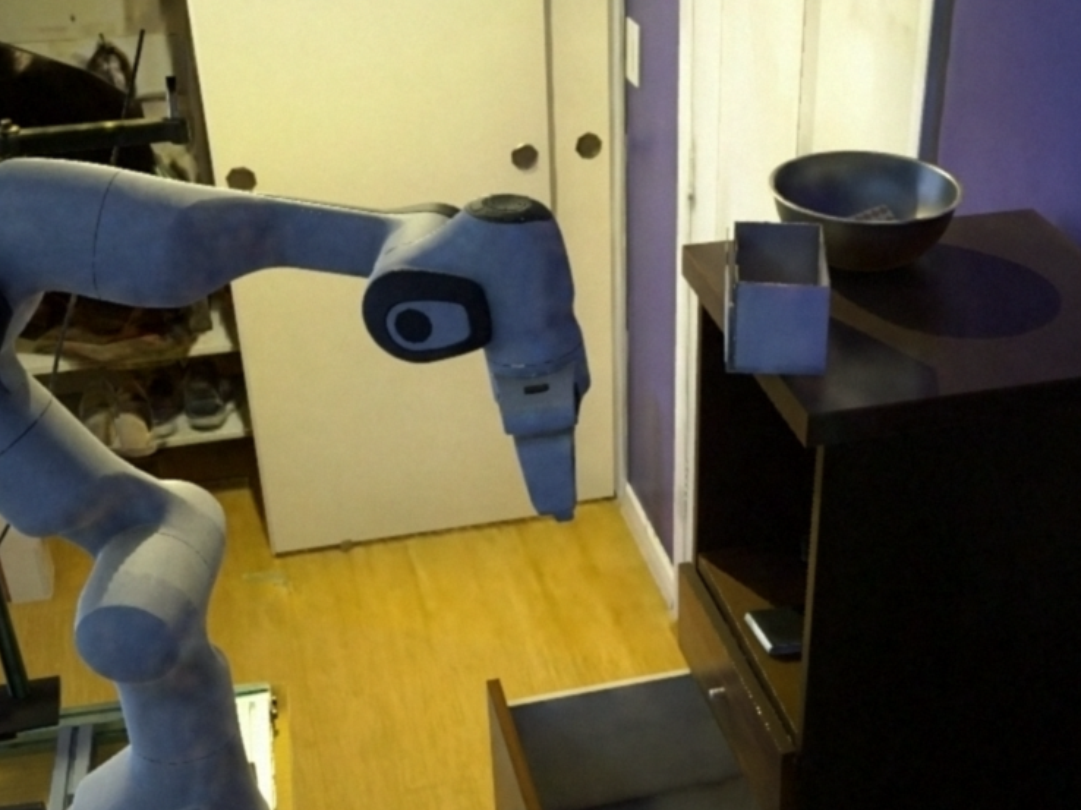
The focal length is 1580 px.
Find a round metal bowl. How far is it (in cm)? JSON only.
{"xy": [919, 210], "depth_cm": 163.6}
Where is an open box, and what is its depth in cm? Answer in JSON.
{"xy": [785, 262], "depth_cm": 147.5}
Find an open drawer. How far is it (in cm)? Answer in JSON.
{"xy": [772, 744], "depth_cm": 158.4}
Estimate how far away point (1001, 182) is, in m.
1.84
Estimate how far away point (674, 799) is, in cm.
198.3
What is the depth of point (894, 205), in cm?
165.3
